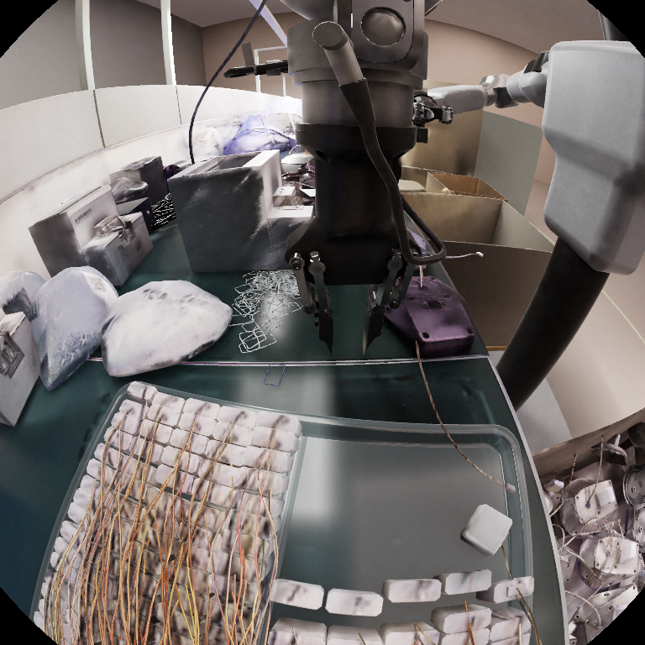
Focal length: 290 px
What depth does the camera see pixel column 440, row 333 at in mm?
255 mm.
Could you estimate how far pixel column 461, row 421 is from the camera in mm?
215 mm.
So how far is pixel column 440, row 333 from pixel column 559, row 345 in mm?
429 mm.
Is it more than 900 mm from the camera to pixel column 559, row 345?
No.
